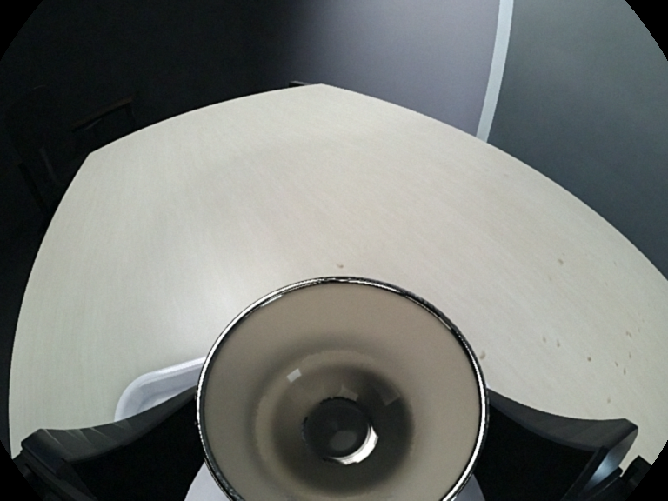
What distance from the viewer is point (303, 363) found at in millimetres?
111

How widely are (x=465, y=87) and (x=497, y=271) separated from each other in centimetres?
102.8

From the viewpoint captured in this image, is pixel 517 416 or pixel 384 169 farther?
pixel 384 169

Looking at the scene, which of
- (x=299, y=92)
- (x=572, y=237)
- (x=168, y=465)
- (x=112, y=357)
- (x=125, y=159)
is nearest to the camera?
(x=168, y=465)

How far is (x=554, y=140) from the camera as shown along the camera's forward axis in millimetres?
450

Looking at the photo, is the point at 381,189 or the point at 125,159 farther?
the point at 125,159

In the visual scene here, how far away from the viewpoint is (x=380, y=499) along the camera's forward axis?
0.063 m

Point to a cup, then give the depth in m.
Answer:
(296, 382), 0.110 m

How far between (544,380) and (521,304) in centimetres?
6.0

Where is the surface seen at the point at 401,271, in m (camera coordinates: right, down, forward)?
(0.048, 0.015, 0.183)

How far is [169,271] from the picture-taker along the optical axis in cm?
18.1

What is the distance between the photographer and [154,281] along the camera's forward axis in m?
0.173

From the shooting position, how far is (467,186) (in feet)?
0.894

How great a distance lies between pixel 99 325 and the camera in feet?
0.459

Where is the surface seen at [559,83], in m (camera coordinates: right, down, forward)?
(0.526, -0.390, 0.365)

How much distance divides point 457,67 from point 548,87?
0.552 meters

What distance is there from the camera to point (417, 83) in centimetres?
102.6

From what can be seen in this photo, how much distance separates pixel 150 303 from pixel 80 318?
0.258 ft
